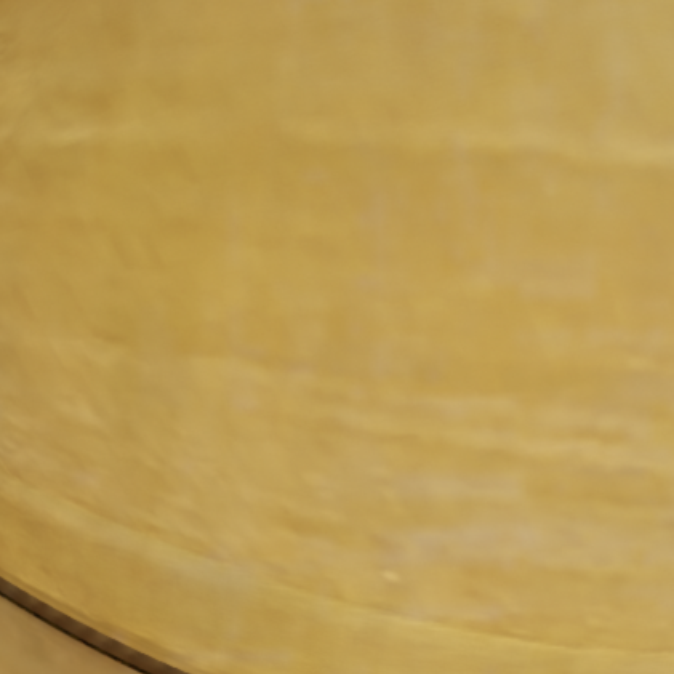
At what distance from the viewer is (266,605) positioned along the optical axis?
11.65 inches

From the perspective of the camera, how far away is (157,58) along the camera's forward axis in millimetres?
271

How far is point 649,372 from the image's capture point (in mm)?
218

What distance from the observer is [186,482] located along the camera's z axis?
30.0 centimetres

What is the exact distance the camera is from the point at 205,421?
0.952 ft

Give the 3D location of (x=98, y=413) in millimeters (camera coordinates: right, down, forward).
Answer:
(-128, 44, 314)

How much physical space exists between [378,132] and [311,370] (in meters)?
0.106

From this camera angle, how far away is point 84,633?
15.00 inches

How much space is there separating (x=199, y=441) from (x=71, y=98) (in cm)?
19.5

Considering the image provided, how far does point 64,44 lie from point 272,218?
0.169 meters

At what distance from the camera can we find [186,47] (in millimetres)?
265

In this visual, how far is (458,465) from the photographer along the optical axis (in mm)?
251

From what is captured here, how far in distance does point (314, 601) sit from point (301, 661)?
4.4 centimetres

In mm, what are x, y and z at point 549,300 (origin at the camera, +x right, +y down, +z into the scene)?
(83, -13, 228)

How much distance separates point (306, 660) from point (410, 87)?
0.928ft

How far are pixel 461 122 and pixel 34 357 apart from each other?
0.265m

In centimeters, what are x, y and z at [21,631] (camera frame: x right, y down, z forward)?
(-22.2, 21.8, 36.7)

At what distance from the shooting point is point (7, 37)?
0.307 metres
